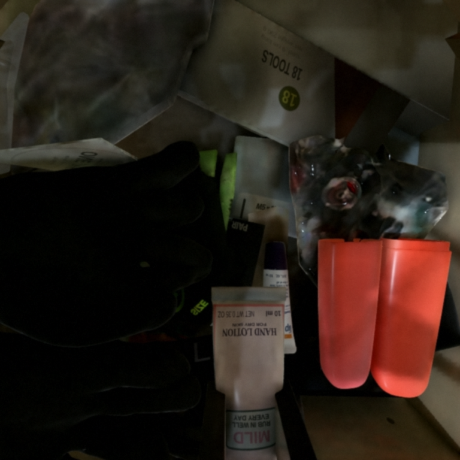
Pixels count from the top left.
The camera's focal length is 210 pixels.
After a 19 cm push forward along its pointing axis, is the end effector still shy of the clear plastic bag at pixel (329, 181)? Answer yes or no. no
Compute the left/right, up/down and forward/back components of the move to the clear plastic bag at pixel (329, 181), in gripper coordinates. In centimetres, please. 6.8 cm right / 10.3 cm up / 7.8 cm forward
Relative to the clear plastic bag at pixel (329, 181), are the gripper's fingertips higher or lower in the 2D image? lower
